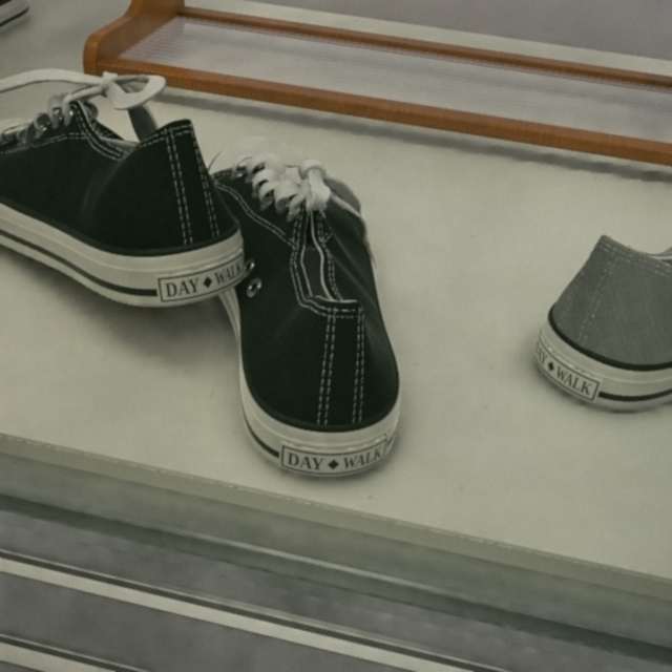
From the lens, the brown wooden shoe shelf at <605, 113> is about sixty-three centimetres away.
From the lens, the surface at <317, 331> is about twenty-nine centimetres away.
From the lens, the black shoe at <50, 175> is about thirty-eight centimetres away.
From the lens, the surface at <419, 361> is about thirty-nine centimetres away.
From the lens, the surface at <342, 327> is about twenty-eight centimetres away.
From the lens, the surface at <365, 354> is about twenty-nine centimetres away.
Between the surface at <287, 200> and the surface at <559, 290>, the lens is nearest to the surface at <287, 200>.
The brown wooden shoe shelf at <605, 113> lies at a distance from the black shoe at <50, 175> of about forty-four centimetres.
